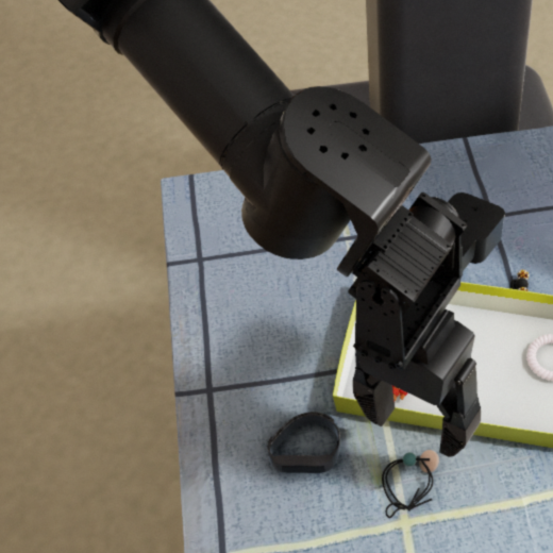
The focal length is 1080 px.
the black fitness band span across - 6.7 cm
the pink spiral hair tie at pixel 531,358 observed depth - 107.4 cm
